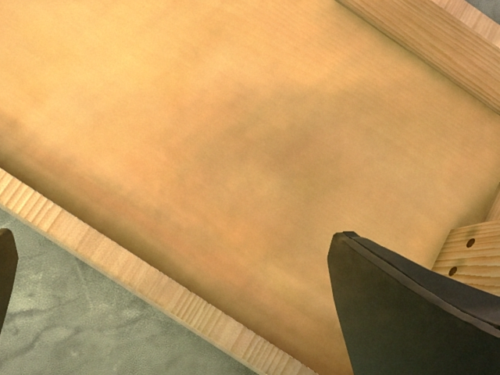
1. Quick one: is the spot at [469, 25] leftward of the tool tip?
no
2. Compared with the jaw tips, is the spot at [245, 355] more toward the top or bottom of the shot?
bottom
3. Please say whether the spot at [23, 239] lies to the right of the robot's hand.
no
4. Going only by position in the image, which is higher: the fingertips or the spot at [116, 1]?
the spot at [116, 1]
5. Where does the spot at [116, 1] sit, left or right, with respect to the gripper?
left
